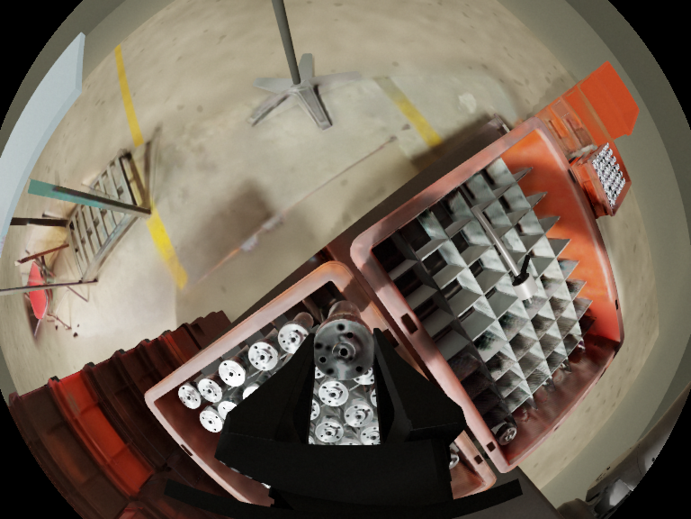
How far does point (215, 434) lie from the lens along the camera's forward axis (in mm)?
285

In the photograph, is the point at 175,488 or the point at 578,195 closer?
the point at 175,488

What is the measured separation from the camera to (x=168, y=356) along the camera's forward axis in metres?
0.655

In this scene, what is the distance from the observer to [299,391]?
93 mm

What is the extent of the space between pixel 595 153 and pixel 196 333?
6.636 ft

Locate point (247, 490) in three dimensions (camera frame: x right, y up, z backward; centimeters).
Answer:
(-14.4, -34.0, -24.5)

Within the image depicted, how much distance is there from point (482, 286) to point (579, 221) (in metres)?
0.192

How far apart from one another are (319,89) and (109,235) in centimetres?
156.7

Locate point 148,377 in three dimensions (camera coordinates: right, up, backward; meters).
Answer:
(-0.565, -0.338, -0.522)

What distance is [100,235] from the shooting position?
44.96 inches

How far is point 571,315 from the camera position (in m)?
0.305

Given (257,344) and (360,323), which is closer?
(360,323)

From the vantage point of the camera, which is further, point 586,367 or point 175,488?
point 586,367

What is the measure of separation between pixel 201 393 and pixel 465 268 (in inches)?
14.76

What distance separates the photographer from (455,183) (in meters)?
0.236

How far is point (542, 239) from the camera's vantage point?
30.0 centimetres

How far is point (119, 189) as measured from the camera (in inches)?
44.34
